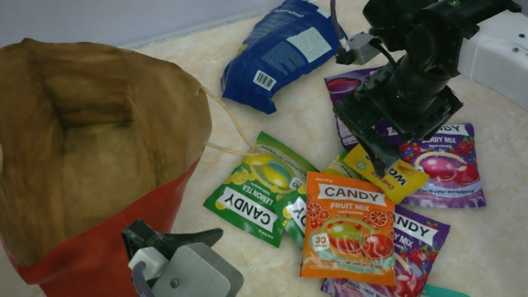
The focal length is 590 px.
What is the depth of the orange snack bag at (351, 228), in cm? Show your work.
Actual span ~ 12.2 cm
Opposite edges: (305, 225), (394, 231)
Span in pixels = sqrt((394 - 305)**2 + (231 - 225)**2) = 89 px
Depth = focal length * actual span / span in pixels = 590 * 12.2 / 89 = 80.9 cm
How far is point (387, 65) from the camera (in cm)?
74.6
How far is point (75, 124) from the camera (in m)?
0.908
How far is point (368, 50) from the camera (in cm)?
74.1
